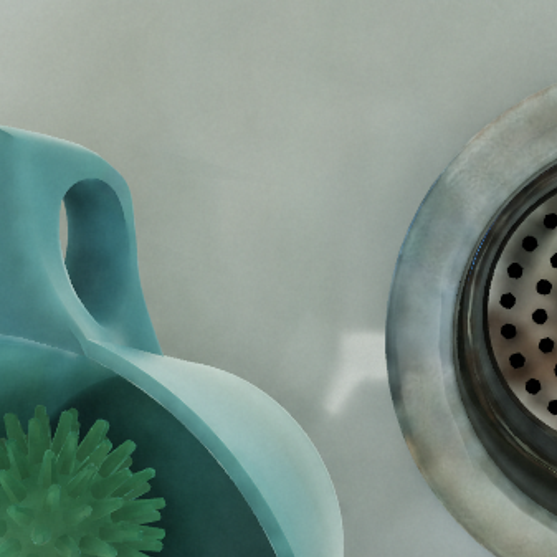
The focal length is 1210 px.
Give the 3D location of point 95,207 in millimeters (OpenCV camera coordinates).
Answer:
(-26, -10, 177)

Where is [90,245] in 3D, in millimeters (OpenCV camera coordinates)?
(-27, -5, 180)

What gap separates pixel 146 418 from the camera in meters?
0.22

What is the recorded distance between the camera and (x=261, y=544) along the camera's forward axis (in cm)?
21.5

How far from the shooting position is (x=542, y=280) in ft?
0.97

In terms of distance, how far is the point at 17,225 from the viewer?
152 mm

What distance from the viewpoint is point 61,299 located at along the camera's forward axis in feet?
0.51

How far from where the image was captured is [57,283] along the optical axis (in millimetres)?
156

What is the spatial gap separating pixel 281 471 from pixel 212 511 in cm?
5.1

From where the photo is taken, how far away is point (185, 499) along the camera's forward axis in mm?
219

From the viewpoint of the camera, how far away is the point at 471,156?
0.25m

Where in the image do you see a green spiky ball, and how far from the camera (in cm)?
(68,531), 19.7 cm
